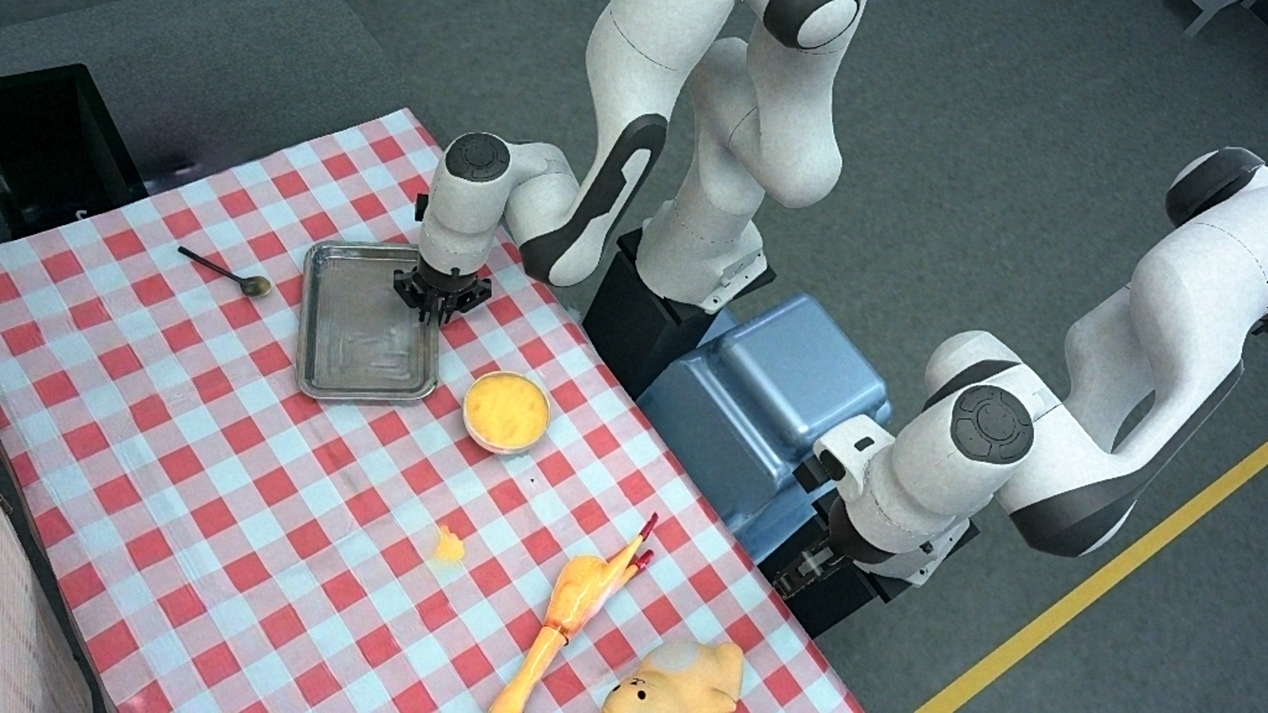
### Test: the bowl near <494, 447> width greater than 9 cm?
Yes.

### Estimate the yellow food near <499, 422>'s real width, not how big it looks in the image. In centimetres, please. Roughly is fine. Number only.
11

